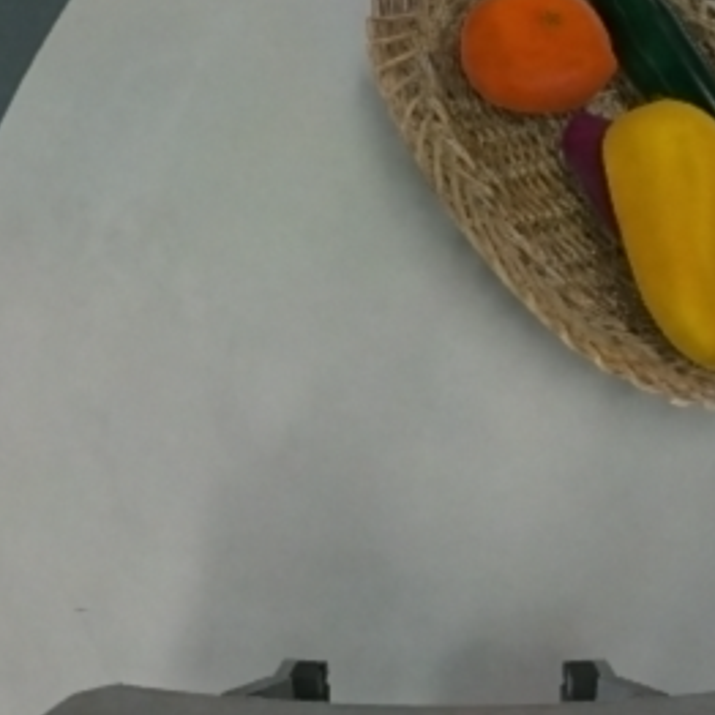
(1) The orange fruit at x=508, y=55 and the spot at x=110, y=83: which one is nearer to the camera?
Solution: orange fruit at x=508, y=55
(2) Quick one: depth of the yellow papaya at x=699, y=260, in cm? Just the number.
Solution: 21.7
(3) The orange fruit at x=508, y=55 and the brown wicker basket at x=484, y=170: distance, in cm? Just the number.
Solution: 6.0
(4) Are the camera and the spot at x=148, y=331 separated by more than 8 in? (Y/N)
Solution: Y.
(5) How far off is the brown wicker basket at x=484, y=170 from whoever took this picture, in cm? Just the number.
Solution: 28.9
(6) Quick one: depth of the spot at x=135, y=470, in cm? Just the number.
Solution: 32.1
